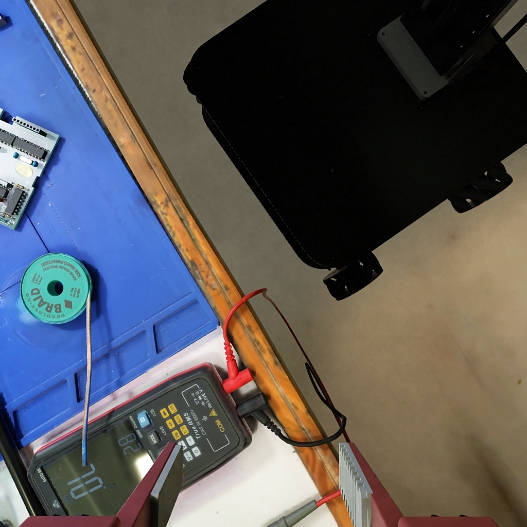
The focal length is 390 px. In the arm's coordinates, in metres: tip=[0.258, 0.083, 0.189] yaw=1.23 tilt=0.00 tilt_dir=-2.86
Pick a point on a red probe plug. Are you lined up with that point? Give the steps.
Red probe plug: pixel (244, 378)
Where the gripper would land: (262, 400)
Error right in the picture ~ -0.012 m
Error up in the picture ~ 0.015 m
Picture right, in the arm's axes = (cos(yaw), sin(yaw)) = (cos(1.23), sin(1.23)) = (0.334, 0.942)
Picture up, in the arm's axes = (-sin(yaw), cos(yaw)) = (-0.942, 0.334)
Move = error right * picture right + error up * picture up = -0.012 * (0.334, 0.942) + 0.015 * (-0.942, 0.334) = (-0.018, -0.006) m
New position = tip + move = (0.258, 0.083) + (-0.018, -0.006) = (0.240, 0.077) m
Distance to move = sqrt((-0.018)**2 + (-0.006)**2) = 0.019 m
Lined up (within 0.02 m)? 0.019 < 0.02, so yes
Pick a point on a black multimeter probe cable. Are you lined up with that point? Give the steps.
Black multimeter probe cable: pixel (343, 418)
Where the gripper would land: (262, 400)
Error right in the picture ~ 0.061 m
Error up in the picture ~ -0.022 m
Picture right, in the arm's axes = (cos(yaw), sin(yaw)) = (cos(1.23), sin(1.23)) = (0.334, 0.942)
Picture up, in the arm's axes = (-sin(yaw), cos(yaw)) = (-0.942, 0.334)
Move = error right * picture right + error up * picture up = 0.061 * (0.334, 0.942) + (-0.022) * (-0.942, 0.334) = (0.041, 0.050) m
New position = tip + move = (0.258, 0.083) + (0.041, 0.050) = (0.299, 0.133) m
Distance to move = sqrt(0.041**2 + 0.050**2) = 0.065 m
Lined up (within 0.02 m)? 0.065 >= 0.02, so no
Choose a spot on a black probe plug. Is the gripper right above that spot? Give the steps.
Black probe plug: pixel (255, 406)
Where the gripper would land: (262, 400)
Error right in the picture ~ -0.004 m
Error up in the picture ~ -0.004 m
Picture right, in the arm's axes = (cos(yaw), sin(yaw)) = (cos(1.23), sin(1.23)) = (0.334, 0.942)
Picture up, in the arm's axes = (-sin(yaw), cos(yaw)) = (-0.942, 0.334)
Move = error right * picture right + error up * picture up = -0.004 * (0.334, 0.942) + (-0.004) * (-0.942, 0.334) = (0.002, -0.005) m
New position = tip + move = (0.258, 0.083) + (0.002, -0.005) = (0.260, 0.078) m
Distance to move = sqrt(0.002**2 + (-0.005)**2) = 0.005 m
Lined up (within 0.02 m)? 0.005 < 0.02, so yes
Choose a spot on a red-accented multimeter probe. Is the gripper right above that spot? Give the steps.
Red-accented multimeter probe: pixel (306, 509)
Where the gripper would land: (262, 400)
Error right in the picture ~ 0.031 m
Error up in the picture ~ -0.076 m
Picture right, in the arm's axes = (cos(yaw), sin(yaw)) = (cos(1.23), sin(1.23)) = (0.334, 0.942)
Picture up, in the arm's axes = (-sin(yaw), cos(yaw)) = (-0.942, 0.334)
Move = error right * picture right + error up * picture up = 0.031 * (0.334, 0.942) + (-0.076) * (-0.942, 0.334) = (0.082, 0.004) m
New position = tip + move = (0.258, 0.083) + (0.082, 0.004) = (0.340, 0.087) m
Distance to move = sqrt(0.082**2 + 0.004**2) = 0.082 m
Lined up (within 0.02 m)? 0.082 >= 0.02, so no
